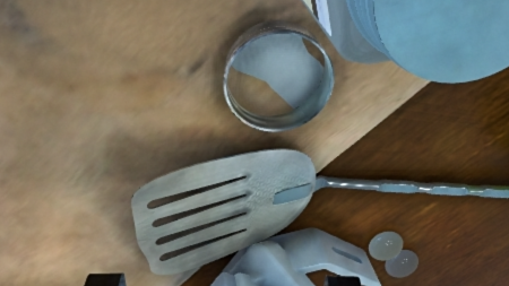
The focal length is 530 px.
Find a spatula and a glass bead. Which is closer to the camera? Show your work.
Spatula: pixel (266, 209), depth ≈ 25.2 cm
Glass bead: pixel (387, 248), depth ≈ 28.6 cm
Comparison: 25.2 < 28.6
Closer: spatula
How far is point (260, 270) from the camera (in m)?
0.260
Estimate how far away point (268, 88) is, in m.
0.220
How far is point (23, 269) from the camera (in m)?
0.257
